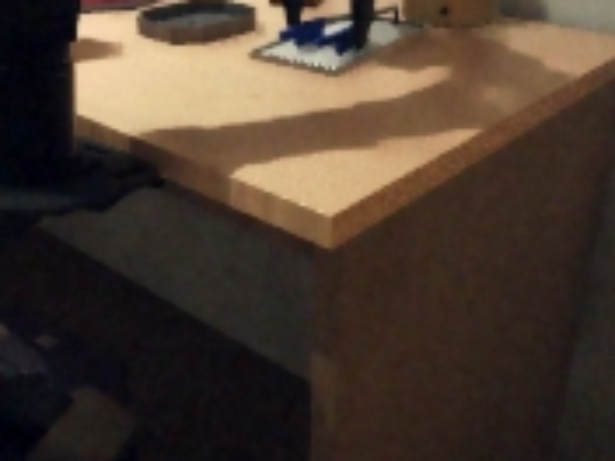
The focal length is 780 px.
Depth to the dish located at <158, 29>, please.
81.4 cm
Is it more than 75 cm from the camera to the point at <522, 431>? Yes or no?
yes
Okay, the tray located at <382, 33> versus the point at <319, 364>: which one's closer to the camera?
the point at <319, 364>
